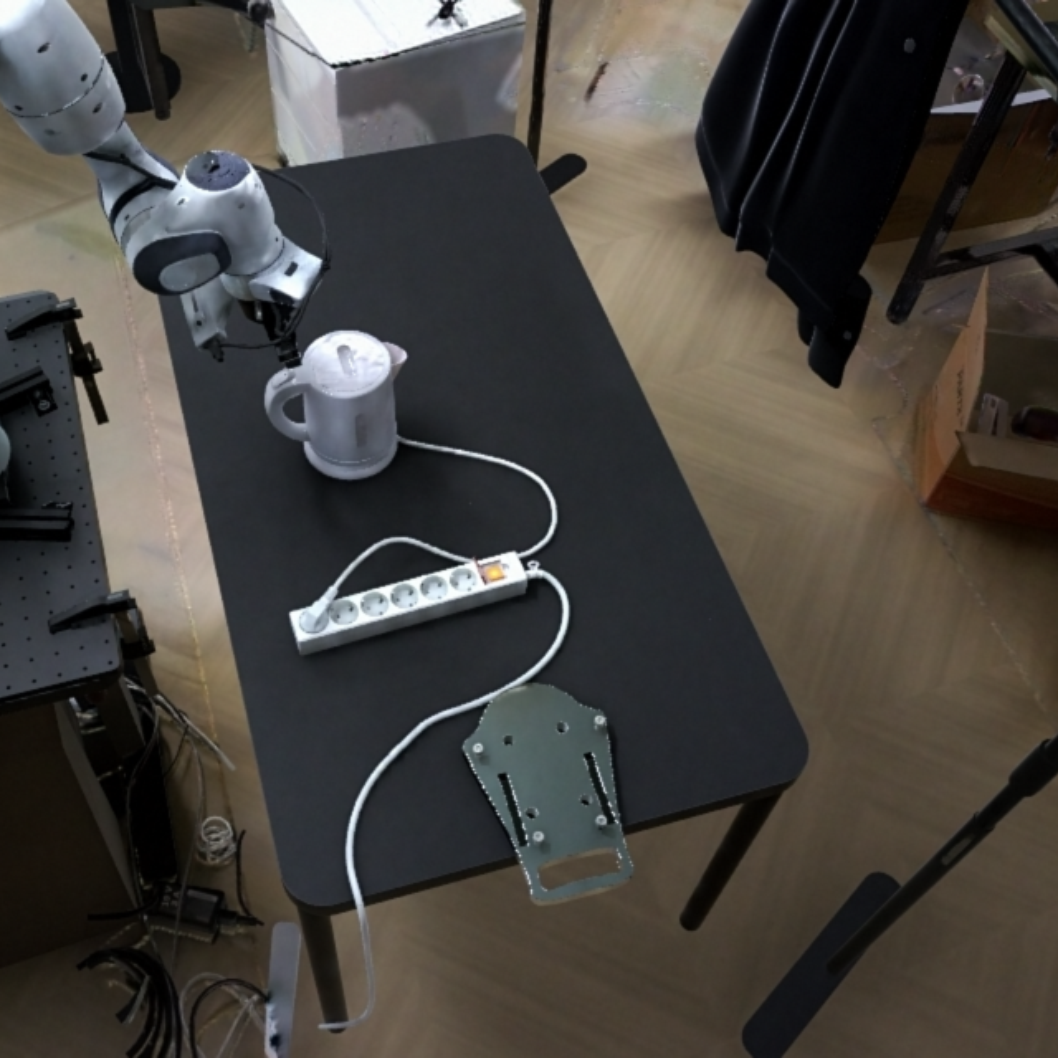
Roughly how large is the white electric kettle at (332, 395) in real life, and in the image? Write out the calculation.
True span: about 19.1 cm
Edges: (324, 461), (341, 330)
Span in the image = sqrt((341 - 324)^2 + (461 - 330)^2) = 132 px
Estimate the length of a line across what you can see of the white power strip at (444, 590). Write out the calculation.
True span: about 35.1 cm
Edges: (294, 633), (538, 564)
Span in the image = sqrt((538 - 294)^2 + (633 - 564)^2) = 254 px
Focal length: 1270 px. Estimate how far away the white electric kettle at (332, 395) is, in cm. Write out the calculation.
Distance from the camera = focal length * true span / span in the image = 1270 * 19.1 / 132 = 183.8 cm
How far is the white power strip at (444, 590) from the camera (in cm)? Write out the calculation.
Distance from the camera = focal length * true span / span in the image = 1270 * 35.1 / 254 = 175.5 cm
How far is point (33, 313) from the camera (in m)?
1.800
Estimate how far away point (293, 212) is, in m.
2.170
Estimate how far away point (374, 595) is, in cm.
171.1
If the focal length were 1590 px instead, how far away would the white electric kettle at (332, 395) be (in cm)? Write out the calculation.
Distance from the camera = focal length * true span / span in the image = 1590 * 19.1 / 132 = 230.1 cm
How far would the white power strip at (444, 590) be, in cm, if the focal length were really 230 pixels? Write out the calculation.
Distance from the camera = focal length * true span / span in the image = 230 * 35.1 / 254 = 31.8 cm
